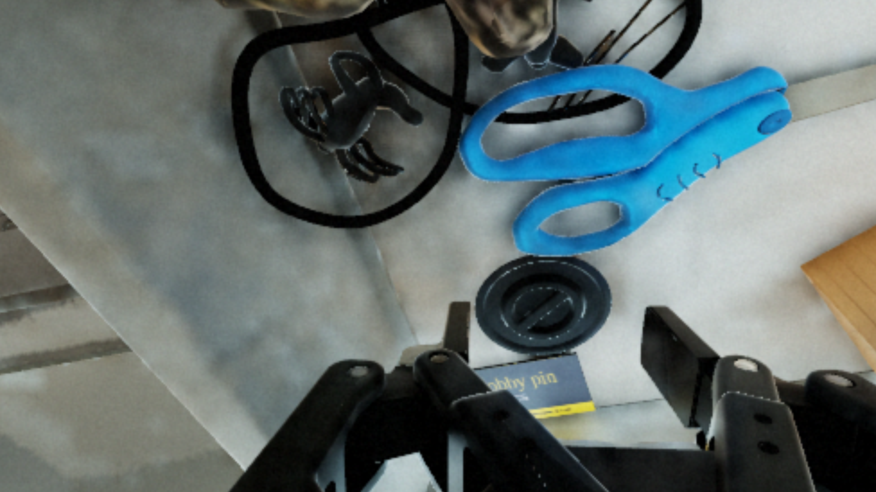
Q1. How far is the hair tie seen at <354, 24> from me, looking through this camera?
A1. 4.4 inches

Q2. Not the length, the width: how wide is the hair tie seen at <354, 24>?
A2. 2.3 inches

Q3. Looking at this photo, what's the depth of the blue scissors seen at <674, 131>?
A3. 5.2 inches

